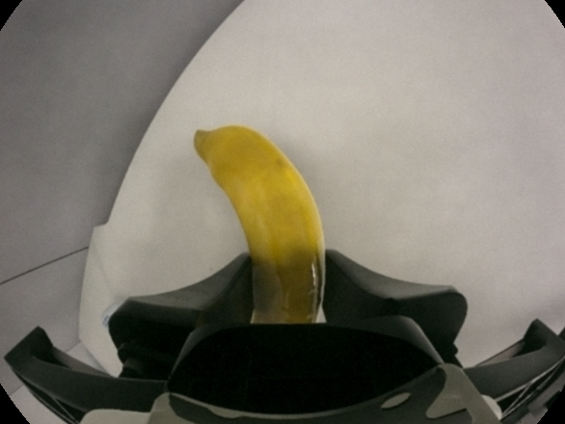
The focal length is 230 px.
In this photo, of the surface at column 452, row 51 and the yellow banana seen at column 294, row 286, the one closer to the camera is the yellow banana seen at column 294, row 286.
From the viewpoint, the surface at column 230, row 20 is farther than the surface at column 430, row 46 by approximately 0.03 m.
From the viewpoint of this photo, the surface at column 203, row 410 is 0.01 m away.
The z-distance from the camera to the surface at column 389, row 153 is 0.15 m.
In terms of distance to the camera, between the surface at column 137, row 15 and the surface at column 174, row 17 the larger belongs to the surface at column 174, row 17.
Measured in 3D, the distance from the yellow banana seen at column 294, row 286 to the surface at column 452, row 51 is 0.21 m.
